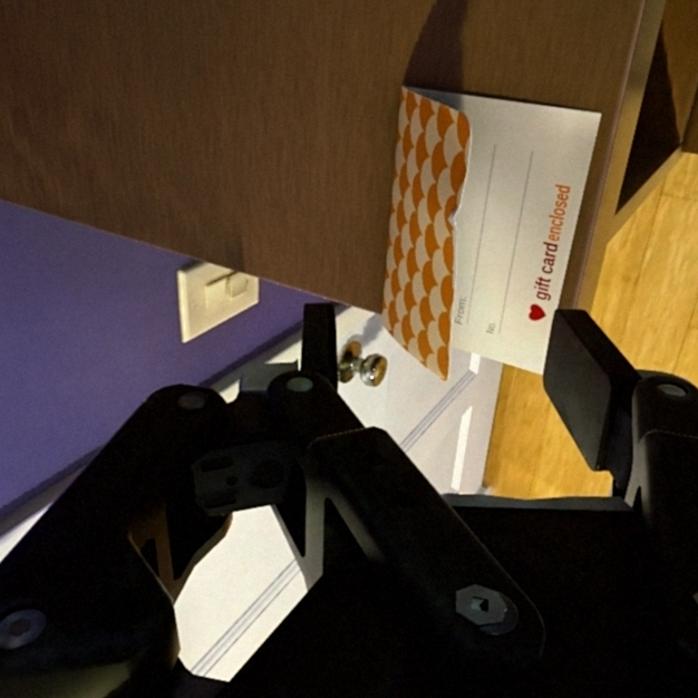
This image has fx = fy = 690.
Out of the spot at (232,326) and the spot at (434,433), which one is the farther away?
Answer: the spot at (434,433)
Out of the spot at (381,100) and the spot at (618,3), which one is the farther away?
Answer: the spot at (381,100)
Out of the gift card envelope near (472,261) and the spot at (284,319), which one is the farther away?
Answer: the spot at (284,319)
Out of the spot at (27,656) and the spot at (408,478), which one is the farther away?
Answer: the spot at (408,478)
